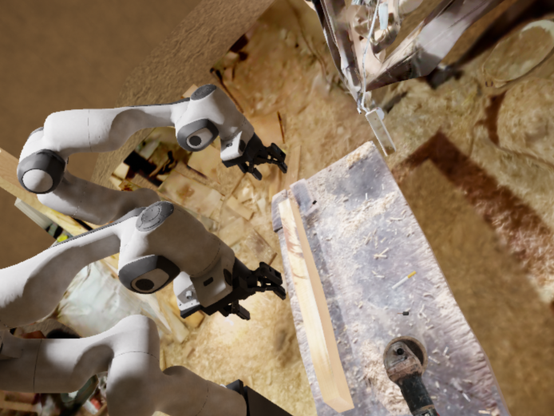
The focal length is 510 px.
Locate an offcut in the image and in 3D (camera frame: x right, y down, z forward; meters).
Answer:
(198, 192), at (-0.396, -0.076, 2.552)

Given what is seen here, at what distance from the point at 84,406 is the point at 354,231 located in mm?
1809

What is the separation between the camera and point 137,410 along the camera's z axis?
1020mm

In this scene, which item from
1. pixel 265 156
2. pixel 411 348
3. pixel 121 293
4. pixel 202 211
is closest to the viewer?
pixel 411 348

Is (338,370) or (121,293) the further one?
(121,293)

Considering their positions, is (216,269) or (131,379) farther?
(131,379)

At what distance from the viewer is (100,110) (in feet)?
4.211

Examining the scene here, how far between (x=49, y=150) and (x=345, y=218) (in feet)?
2.751

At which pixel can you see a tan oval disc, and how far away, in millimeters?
(498,73), 1606 millimeters

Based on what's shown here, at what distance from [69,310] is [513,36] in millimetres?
2057

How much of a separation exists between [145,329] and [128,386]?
148 mm

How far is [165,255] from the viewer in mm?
871

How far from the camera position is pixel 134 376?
1.047 m

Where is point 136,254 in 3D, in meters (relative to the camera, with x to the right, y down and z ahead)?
(-0.242, 0.080, 0.872)

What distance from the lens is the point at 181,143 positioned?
1.328m

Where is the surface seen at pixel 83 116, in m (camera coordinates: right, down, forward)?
(-0.478, -0.226, 1.253)

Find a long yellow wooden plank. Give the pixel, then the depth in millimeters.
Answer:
[326, 367], 1169 millimeters

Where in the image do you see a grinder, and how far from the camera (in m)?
(397, 357), 1.079 m

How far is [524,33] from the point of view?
1577 millimetres

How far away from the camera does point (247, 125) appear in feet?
4.456

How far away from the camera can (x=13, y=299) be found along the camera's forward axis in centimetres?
87.8
